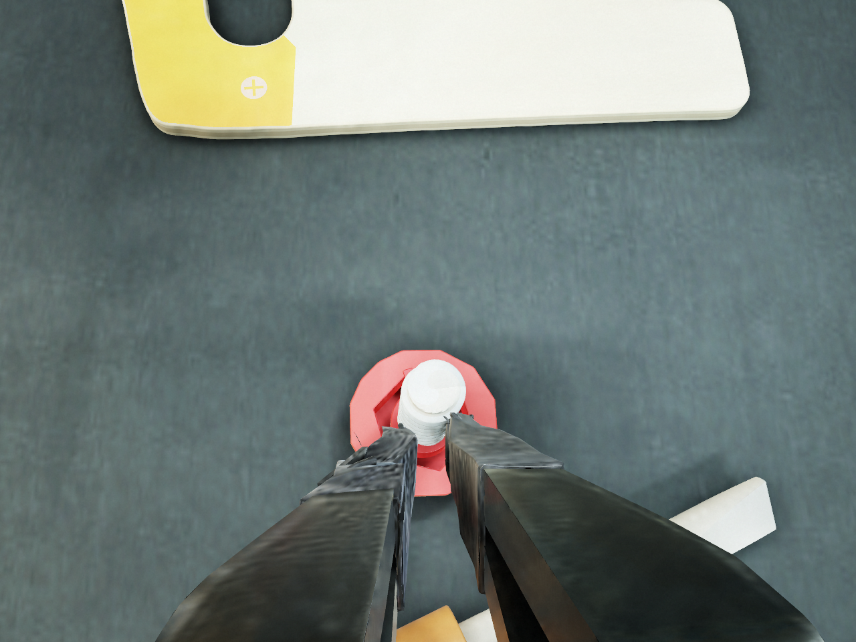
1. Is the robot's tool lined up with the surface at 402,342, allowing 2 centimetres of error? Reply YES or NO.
YES
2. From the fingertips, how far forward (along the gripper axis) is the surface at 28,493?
3.2 centimetres
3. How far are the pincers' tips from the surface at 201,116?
11.3 centimetres
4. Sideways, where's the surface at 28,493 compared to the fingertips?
left 8.9 centimetres
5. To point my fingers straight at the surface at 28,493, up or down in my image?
down
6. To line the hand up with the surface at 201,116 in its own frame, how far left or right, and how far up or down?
left 5.1 centimetres, then up 3.7 centimetres
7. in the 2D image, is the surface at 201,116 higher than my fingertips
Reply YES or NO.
YES
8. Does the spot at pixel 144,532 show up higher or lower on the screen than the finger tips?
lower
